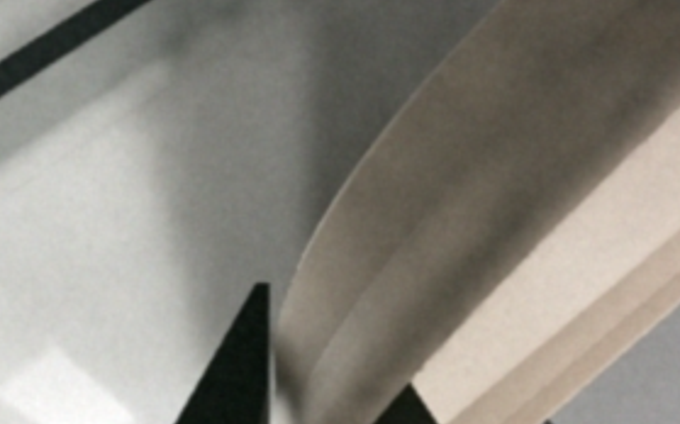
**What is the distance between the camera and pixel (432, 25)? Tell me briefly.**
About 13.3 centimetres.

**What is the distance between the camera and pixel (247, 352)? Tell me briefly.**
About 8.1 centimetres.

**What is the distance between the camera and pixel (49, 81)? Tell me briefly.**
About 9.5 centimetres.

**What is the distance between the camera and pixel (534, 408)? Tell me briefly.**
About 28.2 centimetres.

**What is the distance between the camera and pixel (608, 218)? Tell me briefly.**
About 17.9 centimetres.

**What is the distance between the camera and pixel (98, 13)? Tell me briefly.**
About 10.4 centimetres.

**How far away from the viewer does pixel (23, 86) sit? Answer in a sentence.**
I'd estimate 9.5 centimetres.

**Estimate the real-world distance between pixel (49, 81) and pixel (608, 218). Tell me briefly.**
roughly 12.2 centimetres

